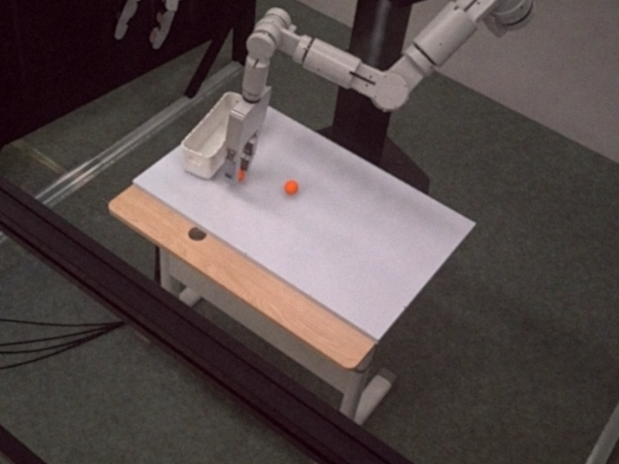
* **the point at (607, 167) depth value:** 11.7 feet
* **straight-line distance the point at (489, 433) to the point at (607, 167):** 4.8 feet
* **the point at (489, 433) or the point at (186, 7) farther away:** the point at (186, 7)
